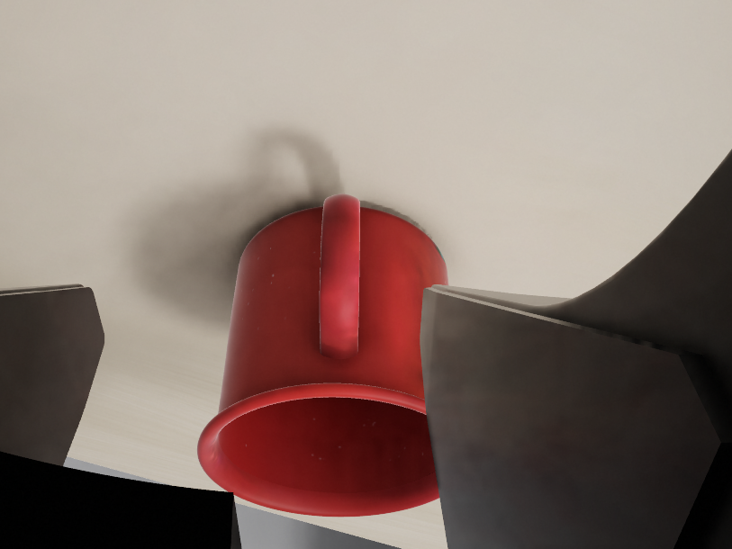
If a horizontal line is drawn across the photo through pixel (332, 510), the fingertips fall above it.
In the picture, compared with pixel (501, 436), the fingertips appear higher.
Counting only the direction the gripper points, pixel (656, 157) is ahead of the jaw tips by 13.4 centimeters.
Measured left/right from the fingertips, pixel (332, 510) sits 0.7 centimeters right.
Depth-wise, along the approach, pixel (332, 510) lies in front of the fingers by 7.5 centimeters.
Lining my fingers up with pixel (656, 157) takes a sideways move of 11.3 centimeters right.
